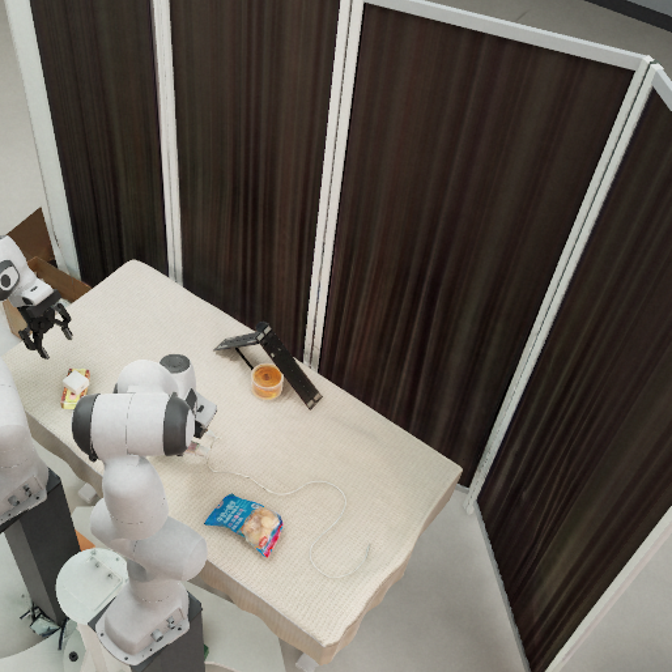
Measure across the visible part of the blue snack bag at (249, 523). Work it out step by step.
Real span ≈ 17.2 cm
Edges: (217, 506), (278, 538)
Span in the image = √((278 - 217)² + (538 - 506)²) = 69 px
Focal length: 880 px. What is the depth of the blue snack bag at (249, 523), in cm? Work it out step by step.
Distance = focal length · real span / span in the image = 880 · 17.2 / 69 = 219.4 cm
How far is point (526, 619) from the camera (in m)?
2.619
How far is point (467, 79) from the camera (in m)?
1.931
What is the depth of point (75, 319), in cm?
260.4
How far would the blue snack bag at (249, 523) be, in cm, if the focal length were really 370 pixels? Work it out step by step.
Distance = focal length · real span / span in the image = 370 · 17.2 / 69 = 92.2 cm
